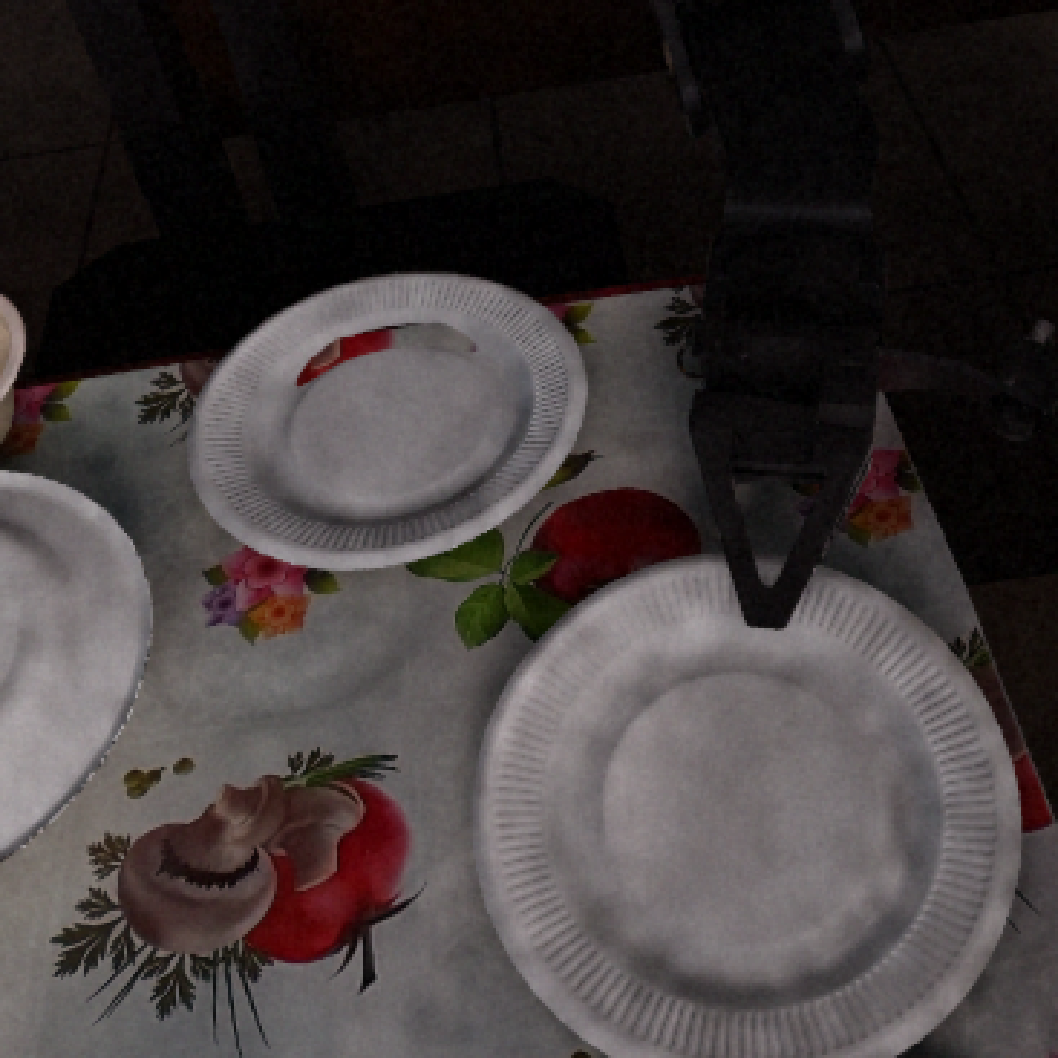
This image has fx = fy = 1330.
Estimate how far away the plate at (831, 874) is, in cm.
44.0
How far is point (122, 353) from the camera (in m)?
1.339
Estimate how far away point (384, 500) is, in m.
0.582
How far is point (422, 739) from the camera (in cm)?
50.2
